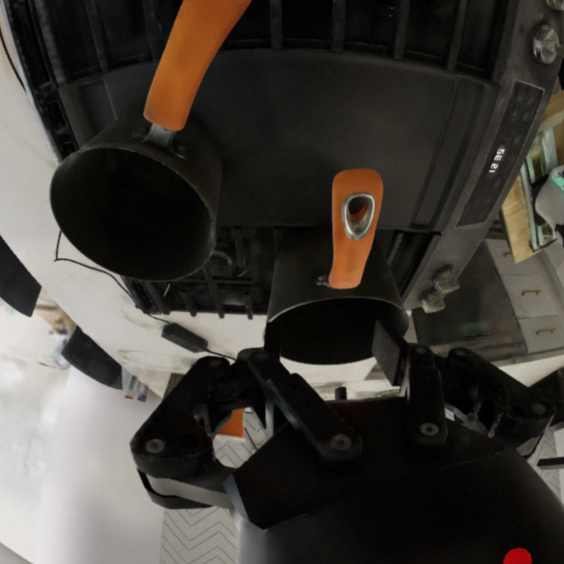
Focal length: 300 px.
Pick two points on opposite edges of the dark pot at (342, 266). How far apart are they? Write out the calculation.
Real span ~ 15.1 cm
Edges: (272, 281), (386, 258)
Span in pixels = sqrt((386 - 272)**2 + (281 - 258)**2) = 116 px
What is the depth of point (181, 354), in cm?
88.6
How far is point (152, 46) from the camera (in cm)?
22.2
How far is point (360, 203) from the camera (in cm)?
36.9
